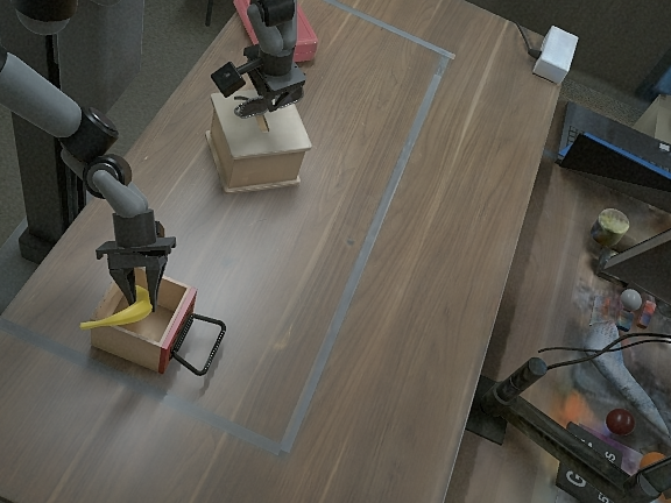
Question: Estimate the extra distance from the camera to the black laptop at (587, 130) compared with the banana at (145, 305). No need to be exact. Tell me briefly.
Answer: Looks like 0.9 meters.

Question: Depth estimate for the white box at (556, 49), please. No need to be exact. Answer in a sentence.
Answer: The camera is 1.8 meters from the white box at (556, 49).

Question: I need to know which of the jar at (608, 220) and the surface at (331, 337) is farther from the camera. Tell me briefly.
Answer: the jar at (608, 220)

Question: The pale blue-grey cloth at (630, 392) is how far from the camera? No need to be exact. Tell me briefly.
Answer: Estimated at 1.5 meters.

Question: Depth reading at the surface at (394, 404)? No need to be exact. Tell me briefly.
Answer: About 1.2 meters from the camera.

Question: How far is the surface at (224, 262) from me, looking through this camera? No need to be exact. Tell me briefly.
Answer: About 1.3 meters.

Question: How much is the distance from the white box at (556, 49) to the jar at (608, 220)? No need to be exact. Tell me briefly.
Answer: 0.4 meters

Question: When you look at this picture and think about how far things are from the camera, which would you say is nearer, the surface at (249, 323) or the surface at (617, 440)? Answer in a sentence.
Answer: The nearer one is the surface at (249, 323).

